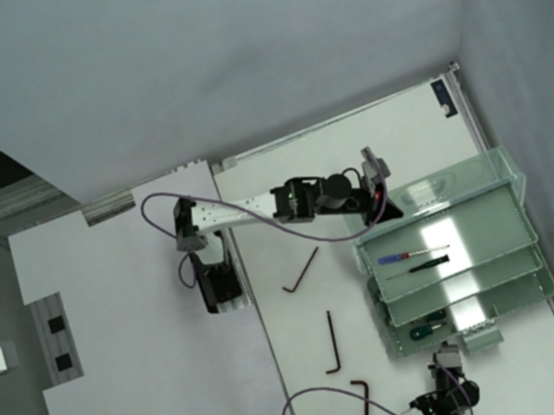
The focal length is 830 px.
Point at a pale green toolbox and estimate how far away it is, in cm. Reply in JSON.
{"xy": [453, 199], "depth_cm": 185.0}
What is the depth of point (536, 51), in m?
1.57
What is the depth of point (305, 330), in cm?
215.5
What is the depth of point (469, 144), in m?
2.22
